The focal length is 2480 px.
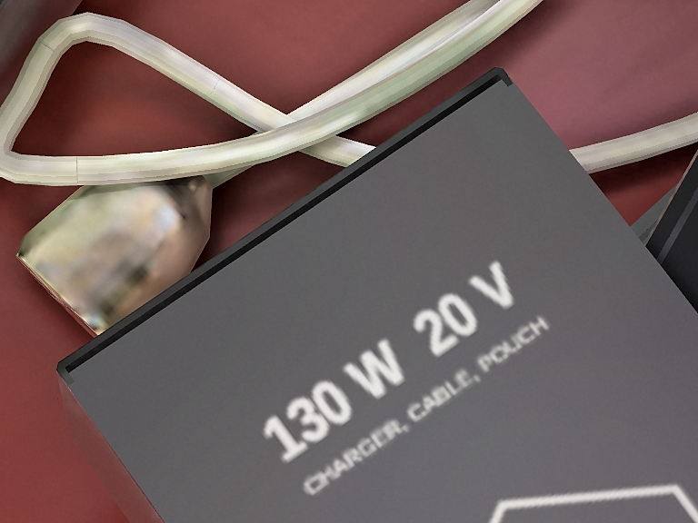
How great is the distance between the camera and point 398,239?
454 millimetres

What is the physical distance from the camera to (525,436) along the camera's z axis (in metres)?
0.444

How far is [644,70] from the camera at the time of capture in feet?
2.033

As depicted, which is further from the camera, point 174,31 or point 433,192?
point 174,31

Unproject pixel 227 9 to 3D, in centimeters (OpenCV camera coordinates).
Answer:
(-3.0, -6.2, 61.5)

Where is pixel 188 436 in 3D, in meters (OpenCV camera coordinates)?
(-0.029, 0.031, 0.442)

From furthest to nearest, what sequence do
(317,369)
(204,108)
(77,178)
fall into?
(204,108)
(77,178)
(317,369)

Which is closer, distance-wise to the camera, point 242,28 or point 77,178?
point 77,178

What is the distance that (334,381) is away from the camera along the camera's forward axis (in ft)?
1.463

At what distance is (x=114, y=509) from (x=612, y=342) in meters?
0.174

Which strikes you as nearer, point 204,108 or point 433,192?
point 433,192

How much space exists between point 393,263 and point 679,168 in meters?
0.179

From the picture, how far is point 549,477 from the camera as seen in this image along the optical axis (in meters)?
0.443

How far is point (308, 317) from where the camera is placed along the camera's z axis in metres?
0.449

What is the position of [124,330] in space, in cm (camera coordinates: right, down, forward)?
(-4.1, 1.2, 45.0)

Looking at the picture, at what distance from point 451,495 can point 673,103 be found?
0.672 ft

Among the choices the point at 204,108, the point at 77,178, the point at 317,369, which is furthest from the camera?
the point at 204,108

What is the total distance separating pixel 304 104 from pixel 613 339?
6.52 inches

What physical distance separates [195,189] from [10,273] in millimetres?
52

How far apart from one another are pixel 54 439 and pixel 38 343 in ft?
0.077

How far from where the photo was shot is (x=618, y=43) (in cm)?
62.1

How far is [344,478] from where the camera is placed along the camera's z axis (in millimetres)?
441

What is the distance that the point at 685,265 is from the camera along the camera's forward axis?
459mm
